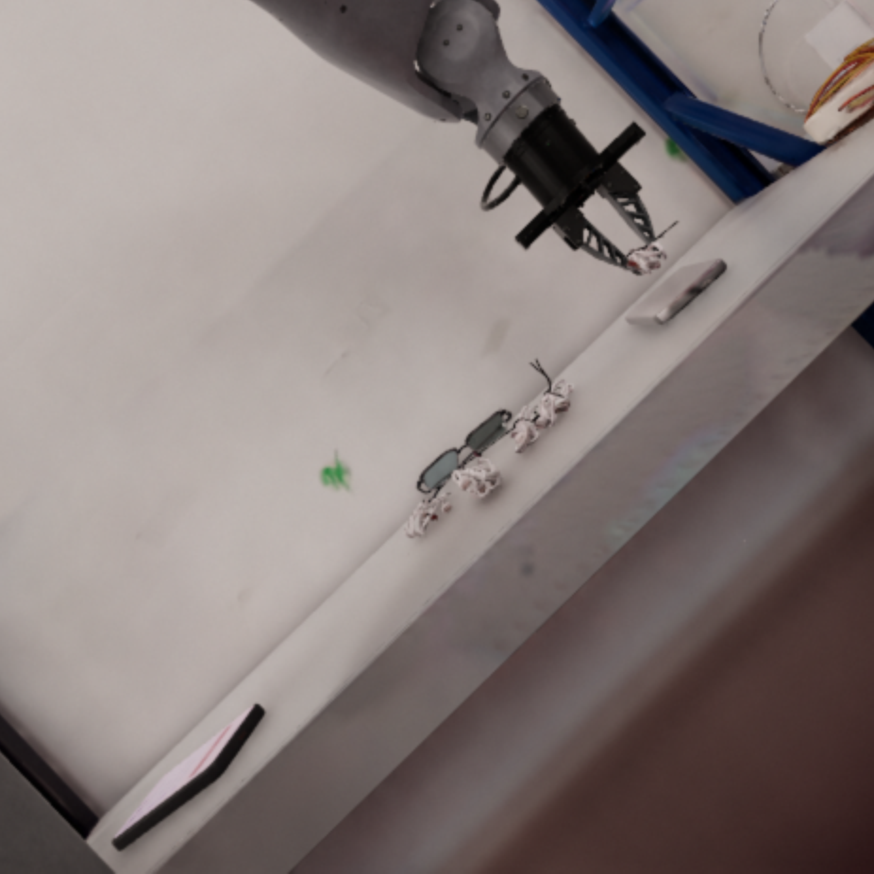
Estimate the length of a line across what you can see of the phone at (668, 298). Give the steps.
Actual span ~ 8.6 cm
Edges: (640, 324), (714, 258)
Span in the image = sqrt((714 - 640)**2 + (324 - 258)**2) = 99 px
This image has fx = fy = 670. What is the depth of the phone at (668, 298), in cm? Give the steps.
Depth = focal length * actual span / span in the image = 670 * 8.6 / 99 = 58.2 cm
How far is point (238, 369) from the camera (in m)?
0.82
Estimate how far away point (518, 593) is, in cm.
42.2
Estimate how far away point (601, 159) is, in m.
0.59
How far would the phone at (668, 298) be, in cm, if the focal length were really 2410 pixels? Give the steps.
Depth = focal length * actual span / span in the image = 2410 * 8.6 / 99 = 209.4 cm
